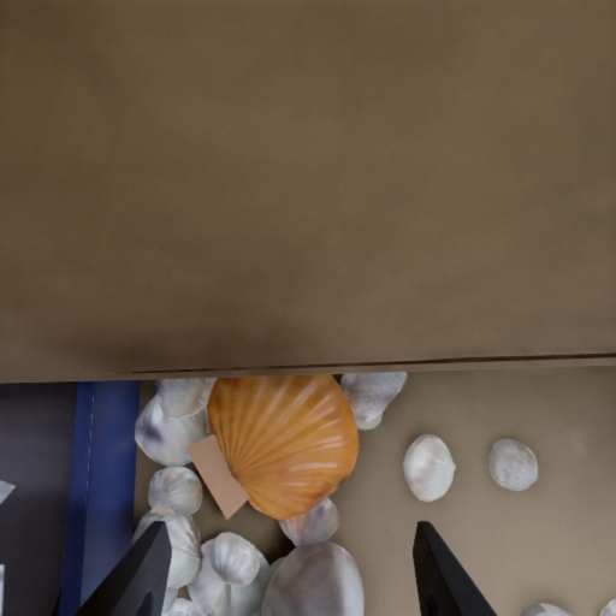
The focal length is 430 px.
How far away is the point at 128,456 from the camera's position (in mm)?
170

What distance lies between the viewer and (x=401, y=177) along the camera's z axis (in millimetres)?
66

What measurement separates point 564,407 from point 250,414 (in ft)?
0.437

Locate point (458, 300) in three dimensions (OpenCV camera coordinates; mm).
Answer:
(34, -2, 99)

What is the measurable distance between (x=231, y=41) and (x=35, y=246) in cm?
4.7

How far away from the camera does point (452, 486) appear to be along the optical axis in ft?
0.582

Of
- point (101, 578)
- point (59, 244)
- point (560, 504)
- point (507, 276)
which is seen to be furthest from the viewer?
point (560, 504)

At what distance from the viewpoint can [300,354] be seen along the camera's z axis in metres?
0.119

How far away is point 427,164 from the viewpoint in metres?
0.064

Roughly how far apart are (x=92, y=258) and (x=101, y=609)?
0.224 ft

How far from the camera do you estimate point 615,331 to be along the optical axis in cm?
11.6

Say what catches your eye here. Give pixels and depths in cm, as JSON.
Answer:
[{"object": "small white seashell", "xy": [507, 465], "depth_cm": 17.4}, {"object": "orange seashell", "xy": [265, 449], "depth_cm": 16.2}]

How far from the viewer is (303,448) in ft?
0.536

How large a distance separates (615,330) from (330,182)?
0.096 metres

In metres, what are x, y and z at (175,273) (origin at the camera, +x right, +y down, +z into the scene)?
(-0.025, -0.006, 0.081)

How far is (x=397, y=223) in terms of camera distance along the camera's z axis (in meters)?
0.075

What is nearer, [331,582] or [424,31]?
[424,31]

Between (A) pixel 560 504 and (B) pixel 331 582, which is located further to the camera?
(A) pixel 560 504
